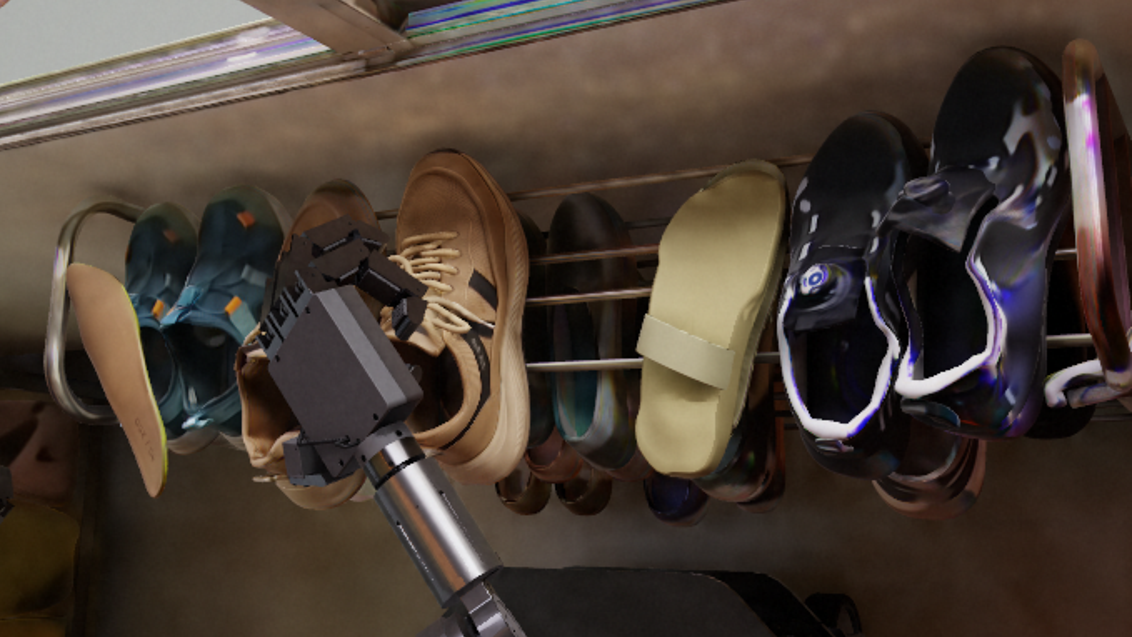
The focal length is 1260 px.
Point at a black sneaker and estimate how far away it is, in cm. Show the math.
Pixel: (1004, 125)
Edge pixels: (941, 428), (1002, 45)
Apparent size = √((1002 - 941)² + (428 - 45)²) = 388 px
Physical size ≈ 26.8 cm
Depth = focal length × physical size / apparent size = 1260 × 26.8 / 388 = 87.0 cm
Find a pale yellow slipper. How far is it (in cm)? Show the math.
Pixel: (701, 354)
Edge pixels: (662, 473), (737, 172)
Apparent size = √((737 - 662)² + (473 - 172)²) = 310 px
Physical size ≈ 24.0 cm
Depth = focal length × physical size / apparent size = 1260 × 24.0 / 310 = 97.5 cm
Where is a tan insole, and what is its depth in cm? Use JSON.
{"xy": [119, 351], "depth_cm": 117.8}
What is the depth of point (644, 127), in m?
1.098
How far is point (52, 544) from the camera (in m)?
2.217
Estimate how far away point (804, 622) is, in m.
1.447
